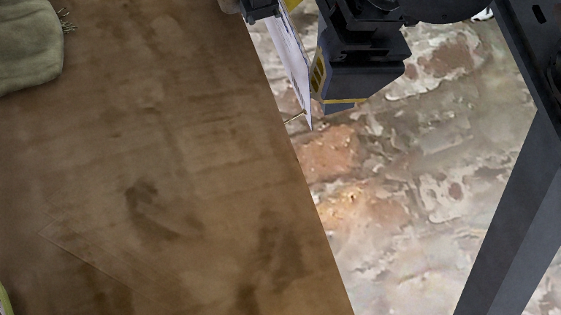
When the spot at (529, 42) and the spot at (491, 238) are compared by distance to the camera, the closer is the spot at (529, 42).
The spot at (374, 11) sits 0.77 meters from the camera.
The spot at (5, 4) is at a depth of 0.79 meters.
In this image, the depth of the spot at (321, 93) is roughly 0.80 meters.
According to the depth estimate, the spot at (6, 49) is 0.77 meters from the camera.
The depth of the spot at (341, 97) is 0.81 meters.
